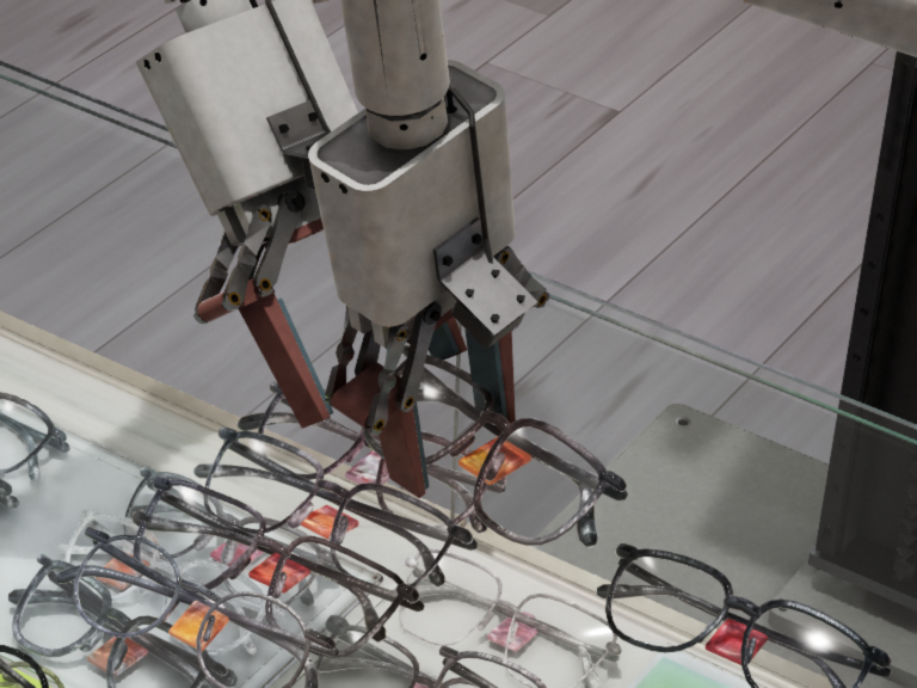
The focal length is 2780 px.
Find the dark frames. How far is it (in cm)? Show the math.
Position in the image: (514, 498)
Endpoints: (474, 505), (532, 418)
Span in pixels = √((532 - 474)² + (505 - 418)²) = 105 px
Actual span ≈ 5.0 cm
Depth = focal length · actual span / span in pixels = 2780 · 5.0 / 105 = 132.4 cm
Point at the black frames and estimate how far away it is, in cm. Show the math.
Position in the image: (660, 608)
Endpoints: (611, 583), (867, 674)
Span in pixels = √((867 - 611)² + (674 - 583)²) = 272 px
Actual span ≈ 13.3 cm
Depth = focal length · actual span / span in pixels = 2780 · 13.3 / 272 = 135.9 cm
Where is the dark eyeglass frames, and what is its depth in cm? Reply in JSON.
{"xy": [271, 637], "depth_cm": 129.0}
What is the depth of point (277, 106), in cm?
130.1
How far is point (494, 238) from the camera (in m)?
1.224
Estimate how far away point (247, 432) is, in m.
1.406
